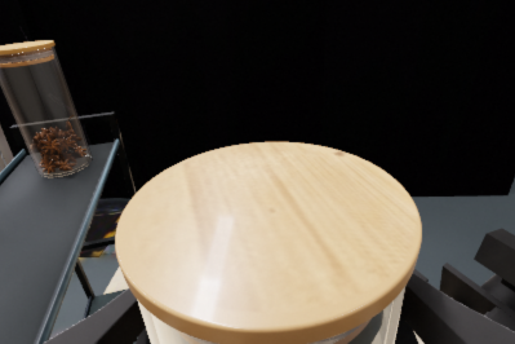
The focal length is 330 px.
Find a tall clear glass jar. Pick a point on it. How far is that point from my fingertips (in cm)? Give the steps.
Where the fingertips would meet: pixel (271, 270), depth ≈ 11.3 cm
Tall clear glass jar: pixel (45, 142), depth ≈ 39.6 cm
Forward = object depth − fingertip depth = 39.6 − 11.3 = 28.3 cm
Right of the fingertips ≈ -25.9 cm
Down from the fingertips ≈ -5.6 cm
Total distance = √(forward² + right² + down²) = √(28.3² + (-25.9)² + (-5.6)²) = 38.8 cm
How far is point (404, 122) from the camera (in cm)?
175.6
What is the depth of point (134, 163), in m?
1.781
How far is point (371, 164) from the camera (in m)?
0.092
